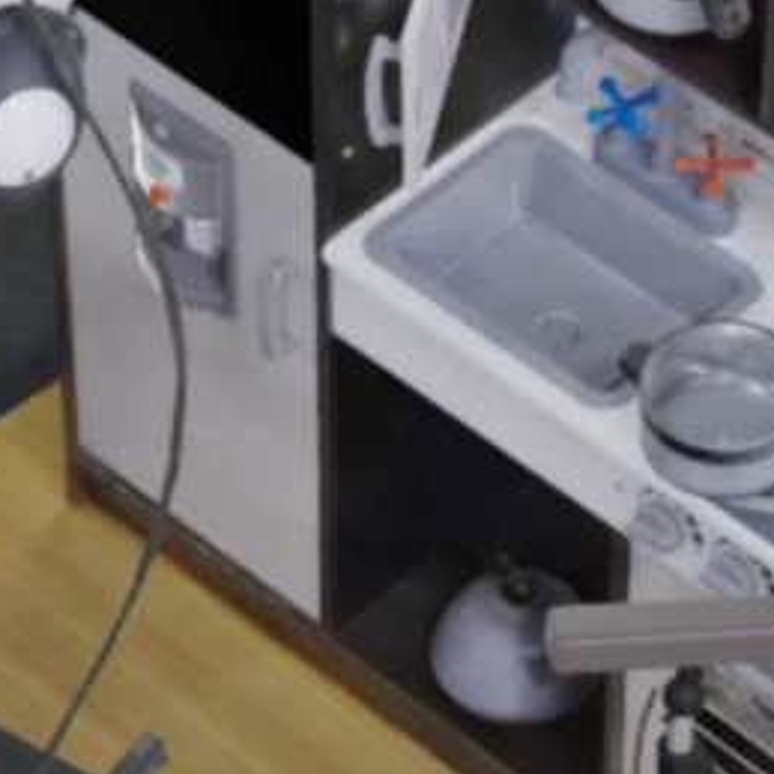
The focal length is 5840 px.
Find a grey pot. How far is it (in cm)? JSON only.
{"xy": [754, 437], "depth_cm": 414.5}
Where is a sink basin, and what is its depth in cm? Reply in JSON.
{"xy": [575, 234], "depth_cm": 437.9}
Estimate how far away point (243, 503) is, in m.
4.590
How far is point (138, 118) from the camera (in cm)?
436.7
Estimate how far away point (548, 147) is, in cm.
435.9
